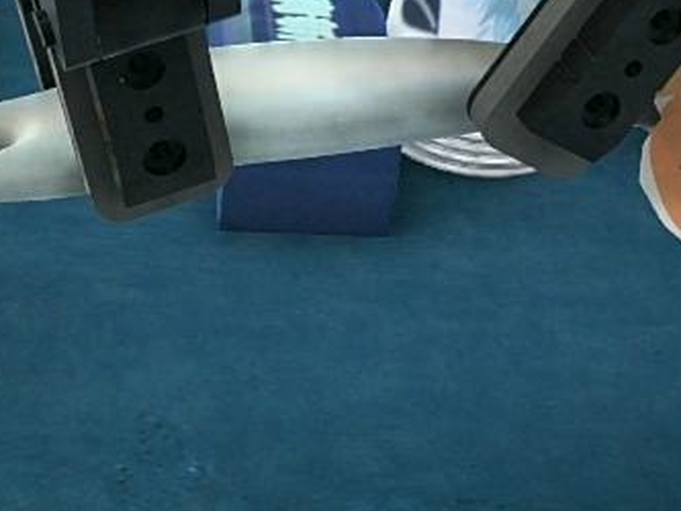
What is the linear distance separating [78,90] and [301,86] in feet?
0.14

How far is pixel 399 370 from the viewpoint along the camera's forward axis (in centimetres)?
65.6

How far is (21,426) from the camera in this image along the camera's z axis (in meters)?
0.61

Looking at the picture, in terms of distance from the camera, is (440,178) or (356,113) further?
(440,178)

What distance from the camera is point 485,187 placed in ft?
2.44

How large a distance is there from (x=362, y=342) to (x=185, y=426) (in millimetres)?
67

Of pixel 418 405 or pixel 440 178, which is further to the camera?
pixel 440 178

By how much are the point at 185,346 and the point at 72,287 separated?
4.0cm

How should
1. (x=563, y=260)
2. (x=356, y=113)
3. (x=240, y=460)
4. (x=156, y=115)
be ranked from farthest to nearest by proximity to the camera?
1. (x=563, y=260)
2. (x=240, y=460)
3. (x=356, y=113)
4. (x=156, y=115)

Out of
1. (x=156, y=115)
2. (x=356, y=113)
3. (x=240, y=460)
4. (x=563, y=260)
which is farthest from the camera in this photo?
(x=563, y=260)

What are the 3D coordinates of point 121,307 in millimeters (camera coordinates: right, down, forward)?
(-62, 15, 662)

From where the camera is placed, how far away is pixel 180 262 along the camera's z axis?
68.4cm

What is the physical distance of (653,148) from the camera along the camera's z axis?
370 millimetres

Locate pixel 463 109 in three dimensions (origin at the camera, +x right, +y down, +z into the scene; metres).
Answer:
(0.020, -0.023, 0.366)

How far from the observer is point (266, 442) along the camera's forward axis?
621mm

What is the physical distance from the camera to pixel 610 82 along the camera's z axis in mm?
338

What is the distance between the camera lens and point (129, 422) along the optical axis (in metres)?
0.62

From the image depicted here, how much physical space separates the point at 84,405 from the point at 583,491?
13.7 cm

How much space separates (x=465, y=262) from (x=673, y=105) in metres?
0.33

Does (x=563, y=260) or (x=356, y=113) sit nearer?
(x=356, y=113)

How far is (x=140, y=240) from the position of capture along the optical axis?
69.1 centimetres

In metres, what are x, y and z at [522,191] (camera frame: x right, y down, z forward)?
(0.059, -0.021, 0.744)

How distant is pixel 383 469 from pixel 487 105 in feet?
0.94
